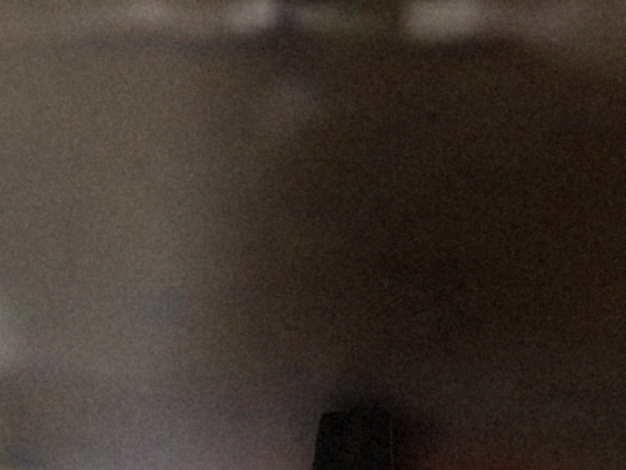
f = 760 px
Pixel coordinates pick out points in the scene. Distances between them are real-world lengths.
The distance separating the spot at <129, 295> and the spot at <525, 360> is roughly 6.3 cm.
From the viewpoint of this photo, the spot at <129, 295> is 12.4 cm away.
A straight line from the spot at <127, 418> to the spot at <304, 195> would be 4.9 cm long.
The camera sees the spot at <127, 418> at a depth of 13.0 cm.
The range from the camera to the spot at <469, 108> is 10.9 cm.
The camera sees the spot at <304, 195> at a depth of 11.6 cm.
The depth of the spot at <308, 326> is 12.1 cm.
